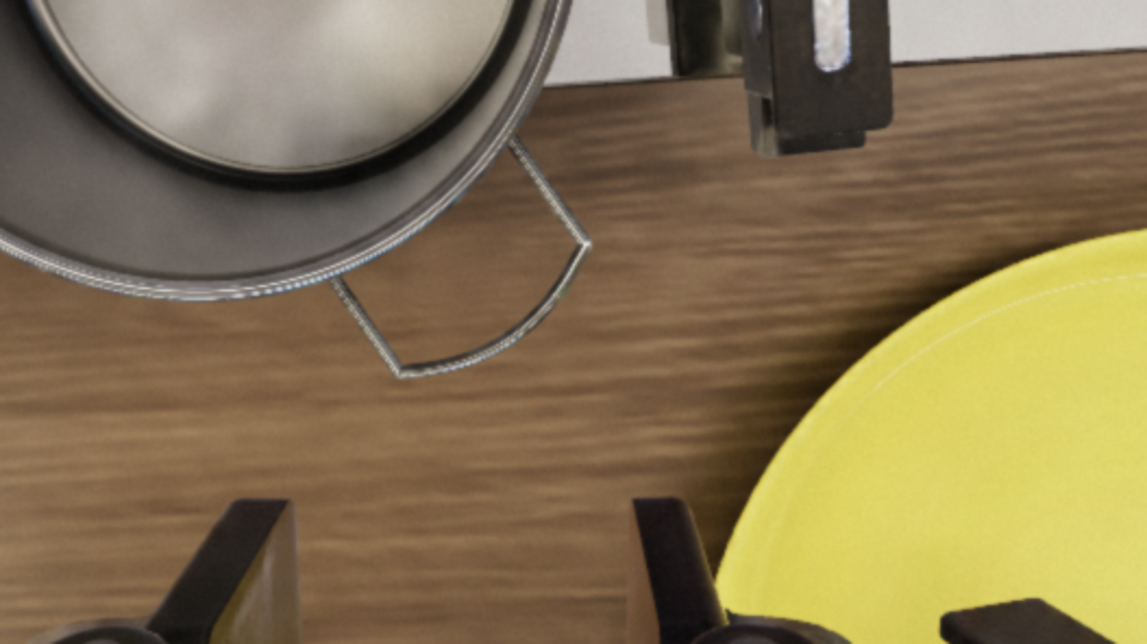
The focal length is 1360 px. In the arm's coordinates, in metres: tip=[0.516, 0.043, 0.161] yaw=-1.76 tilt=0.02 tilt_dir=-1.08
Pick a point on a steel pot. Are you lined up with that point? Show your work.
Steel pot: at (170, 68)
Going straight down, the gripper lands at: (486, 335)
Offset right in the picture ≈ -0.052 m
Offset up in the picture ≈ 0.053 m
Picture right, in the arm's axes = (cos(yaw), sin(yaw)) = (cos(-1.76), sin(-1.76)) = (-0.188, -0.982)
Picture up, in the arm's axes = (-sin(yaw), cos(yaw)) = (0.982, -0.188)
Move = offset right × picture right + offset up × picture up = -0.052 × (-0.188, -0.982) + 0.053 × (0.982, -0.188) = (0.062, 0.041) m
Target = tip + move = (0.516, 0.043) + (0.062, 0.041) = (0.578, 0.084) m
Distance to move = √(0.062² + 0.041²) = 0.074 m
Lined up (within 0.02 m)? 0.074 ≥ 0.02, so no
